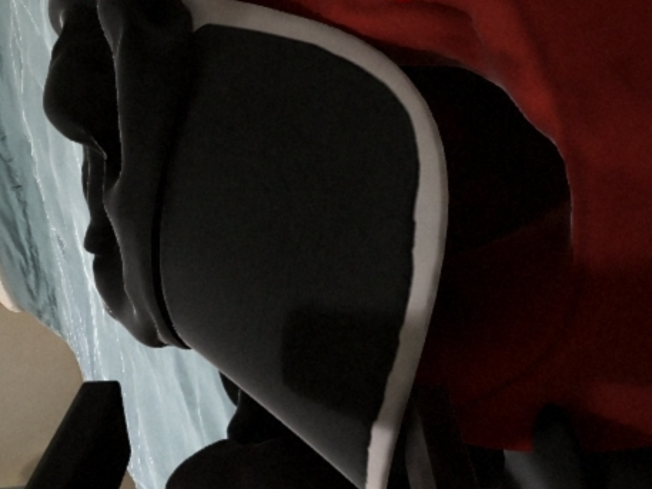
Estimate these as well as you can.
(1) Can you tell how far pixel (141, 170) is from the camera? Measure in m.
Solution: Approximately 0.151 metres
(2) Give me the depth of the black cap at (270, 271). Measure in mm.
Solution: Approximately 134 millimetres
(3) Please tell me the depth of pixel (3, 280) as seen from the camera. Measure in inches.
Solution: Approximately 53.1 inches
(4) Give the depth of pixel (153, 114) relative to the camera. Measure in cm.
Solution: Approximately 15.3 centimetres
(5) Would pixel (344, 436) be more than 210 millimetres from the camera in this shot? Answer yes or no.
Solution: No
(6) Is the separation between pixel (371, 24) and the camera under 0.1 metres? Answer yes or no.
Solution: No
